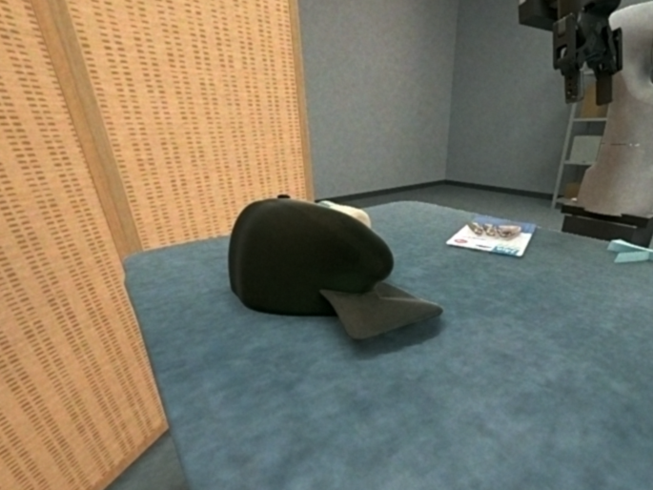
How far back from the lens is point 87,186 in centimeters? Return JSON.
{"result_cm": 85.8}

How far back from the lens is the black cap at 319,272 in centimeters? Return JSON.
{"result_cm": 35.6}

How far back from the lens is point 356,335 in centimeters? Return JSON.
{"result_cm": 29.6}

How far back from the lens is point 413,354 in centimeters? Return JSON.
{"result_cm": 29.3}

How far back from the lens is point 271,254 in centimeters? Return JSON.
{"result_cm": 36.5}

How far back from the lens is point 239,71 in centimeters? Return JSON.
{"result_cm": 101.5}

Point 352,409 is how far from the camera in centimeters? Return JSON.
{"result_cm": 24.0}

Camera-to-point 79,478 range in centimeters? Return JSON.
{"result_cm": 85.8}

